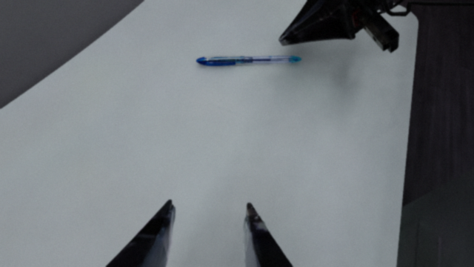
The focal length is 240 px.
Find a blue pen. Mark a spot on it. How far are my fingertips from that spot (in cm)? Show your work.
Where the fingertips would meet: pixel (210, 211), depth ≈ 10.8 cm
Blue pen: pixel (256, 59), depth ≈ 33.3 cm
Ahead = object depth - fingertip depth = 33.3 - 10.8 = 22.5 cm
Right of the fingertips ≈ 3.9 cm
Down from the fingertips ≈ -13.8 cm
Total distance = √(ahead² + right² + down²) = √(22.5² + 3.9² + (-13.8)²) = 26.7 cm
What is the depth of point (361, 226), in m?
0.232
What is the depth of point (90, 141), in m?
0.261
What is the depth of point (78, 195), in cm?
22.9
